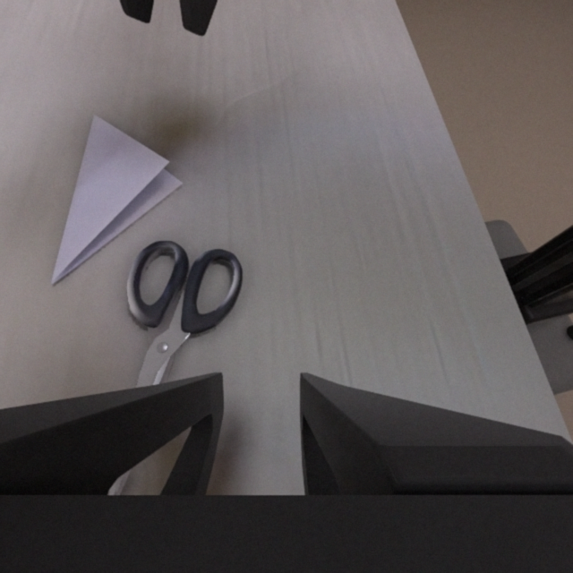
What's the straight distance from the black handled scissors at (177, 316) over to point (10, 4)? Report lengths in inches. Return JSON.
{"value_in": 15.1}

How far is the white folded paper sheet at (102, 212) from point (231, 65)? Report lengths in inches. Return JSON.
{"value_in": 6.8}

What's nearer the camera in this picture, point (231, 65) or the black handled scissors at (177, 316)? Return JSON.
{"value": "black handled scissors at (177, 316)"}

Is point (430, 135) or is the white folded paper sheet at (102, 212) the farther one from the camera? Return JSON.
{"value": "point (430, 135)"}

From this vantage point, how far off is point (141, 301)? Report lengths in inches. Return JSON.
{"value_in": 6.5}

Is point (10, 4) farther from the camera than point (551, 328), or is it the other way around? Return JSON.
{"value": "point (551, 328)"}

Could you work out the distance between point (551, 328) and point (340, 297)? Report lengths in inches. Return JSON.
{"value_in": 32.7}

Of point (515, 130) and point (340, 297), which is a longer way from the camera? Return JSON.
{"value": "point (515, 130)"}

